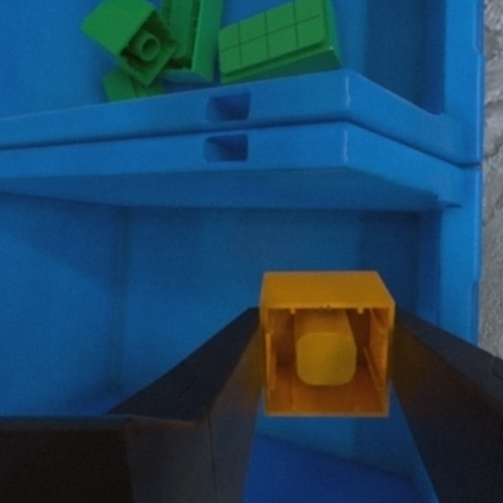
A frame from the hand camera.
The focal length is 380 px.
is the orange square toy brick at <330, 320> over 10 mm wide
yes
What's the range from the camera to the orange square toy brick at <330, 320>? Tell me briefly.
The range from the camera to the orange square toy brick at <330, 320> is 97 mm.
